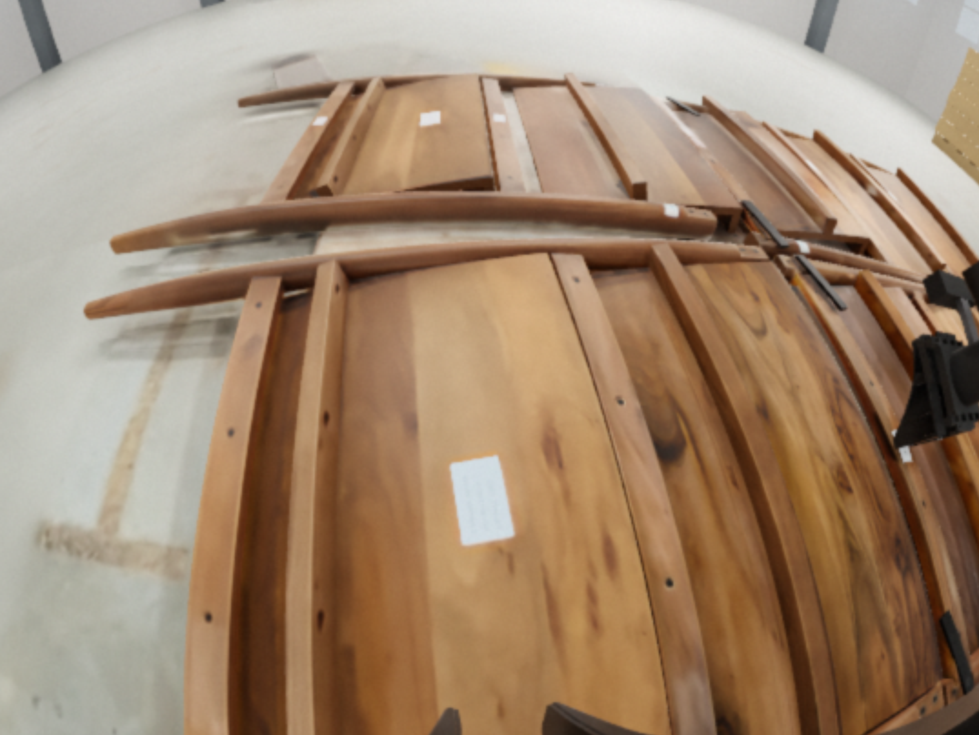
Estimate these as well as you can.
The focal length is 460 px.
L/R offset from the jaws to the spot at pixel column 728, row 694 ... 0.198 m right
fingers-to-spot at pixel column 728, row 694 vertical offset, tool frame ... 0.178 m down
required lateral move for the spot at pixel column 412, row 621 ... Left
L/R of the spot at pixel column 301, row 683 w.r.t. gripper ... Left
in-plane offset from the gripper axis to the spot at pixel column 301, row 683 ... 0.100 m left / 0.135 m down
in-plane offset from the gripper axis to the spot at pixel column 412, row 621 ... 0.033 m left / 0.121 m down
